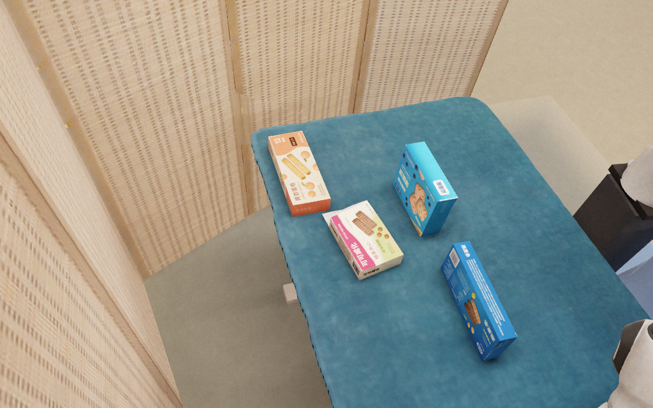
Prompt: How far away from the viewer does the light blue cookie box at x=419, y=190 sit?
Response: roughly 105.6 centimetres

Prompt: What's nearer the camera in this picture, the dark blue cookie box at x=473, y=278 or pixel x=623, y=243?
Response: the dark blue cookie box at x=473, y=278

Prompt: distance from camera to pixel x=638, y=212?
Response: roughly 119.6 centimetres

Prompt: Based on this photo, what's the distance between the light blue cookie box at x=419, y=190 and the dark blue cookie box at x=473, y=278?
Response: roughly 23.2 centimetres

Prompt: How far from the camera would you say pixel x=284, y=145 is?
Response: roughly 118.2 centimetres

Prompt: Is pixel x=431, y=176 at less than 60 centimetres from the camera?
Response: no

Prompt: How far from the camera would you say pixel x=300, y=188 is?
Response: roughly 110.2 centimetres

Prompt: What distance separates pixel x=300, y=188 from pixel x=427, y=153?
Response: roughly 29.8 centimetres

